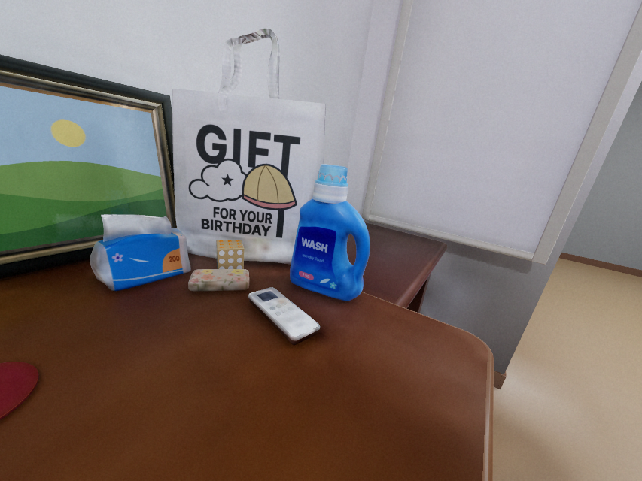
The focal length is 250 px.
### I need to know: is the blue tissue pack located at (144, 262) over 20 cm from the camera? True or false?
True

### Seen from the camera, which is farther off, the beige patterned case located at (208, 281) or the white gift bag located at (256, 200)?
The white gift bag

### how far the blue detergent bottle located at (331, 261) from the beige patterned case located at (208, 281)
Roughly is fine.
23 cm

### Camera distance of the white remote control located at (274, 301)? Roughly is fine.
42 cm

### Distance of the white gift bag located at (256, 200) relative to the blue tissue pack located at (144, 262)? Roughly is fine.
25 cm

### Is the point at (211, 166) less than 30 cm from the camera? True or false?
False

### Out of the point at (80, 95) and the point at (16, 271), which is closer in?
The point at (16, 271)

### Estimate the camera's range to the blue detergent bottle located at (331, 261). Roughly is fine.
47 cm

